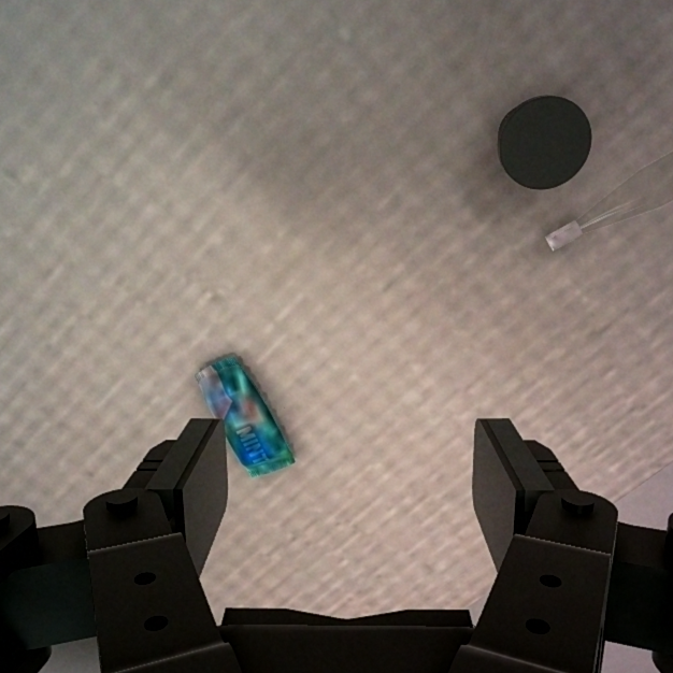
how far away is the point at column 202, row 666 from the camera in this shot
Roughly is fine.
About 7 centimeters.
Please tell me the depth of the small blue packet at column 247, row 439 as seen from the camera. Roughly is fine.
About 30 centimeters.
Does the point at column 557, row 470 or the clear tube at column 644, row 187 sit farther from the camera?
The clear tube at column 644, row 187.
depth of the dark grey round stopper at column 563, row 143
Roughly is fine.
About 23 centimeters.
